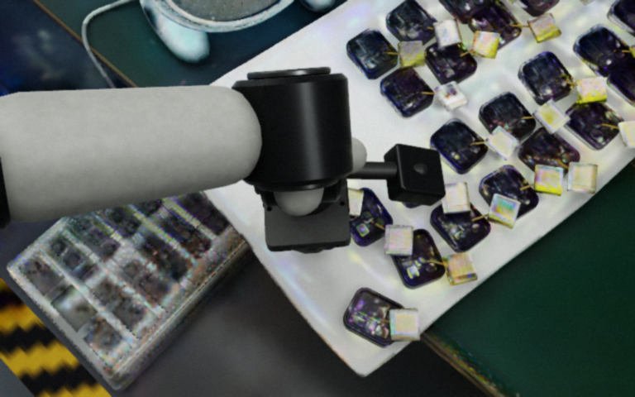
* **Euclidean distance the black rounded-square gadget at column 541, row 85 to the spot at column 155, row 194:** 46.2 centimeters
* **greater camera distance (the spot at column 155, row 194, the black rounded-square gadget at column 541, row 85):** the black rounded-square gadget at column 541, row 85
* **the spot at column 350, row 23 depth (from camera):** 73.1 centimeters
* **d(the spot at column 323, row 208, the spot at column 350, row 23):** 28.5 centimeters
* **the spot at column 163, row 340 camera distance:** 133.0 centimeters
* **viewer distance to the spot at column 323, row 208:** 52.5 centimeters
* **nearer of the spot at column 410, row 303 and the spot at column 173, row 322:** the spot at column 410, row 303
